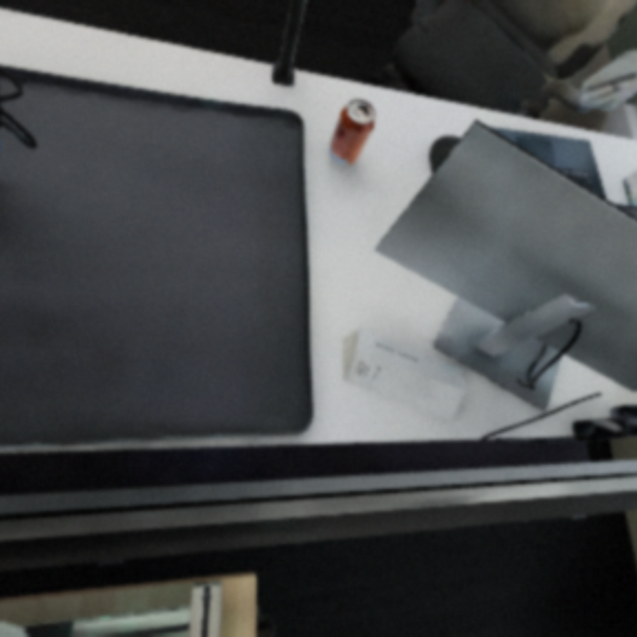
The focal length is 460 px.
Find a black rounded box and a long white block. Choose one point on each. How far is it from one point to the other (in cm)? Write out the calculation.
Black rounded box: pixel (591, 425), depth ~ 85.2 cm
Long white block: pixel (416, 379), depth ~ 80.5 cm
Difference in the image plane ~ 33.9 cm
Depth difference = 85.2 - 80.5 = 4.7 cm
Straight-line distance = sqrt(difference in the image plane**2 + depth difference**2) = sqrt(33.9**2 + 4.7**2) = 34.2 cm
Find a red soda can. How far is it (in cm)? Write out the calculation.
Pixel: (348, 144)
Edges: (336, 161), (366, 101)
Apparent size = sqrt((366 - 336)**2 + (161 - 101)**2) = 67 px
Actual size ~ 12.1 cm
Distance from the camera = focal length * actual size / apparent size = 460 * 12.1 / 67 = 83.1 cm
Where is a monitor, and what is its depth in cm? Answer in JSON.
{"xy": [627, 293], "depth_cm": 60.4}
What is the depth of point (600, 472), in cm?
105.6
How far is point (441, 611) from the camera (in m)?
1.43
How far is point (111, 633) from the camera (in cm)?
57.4
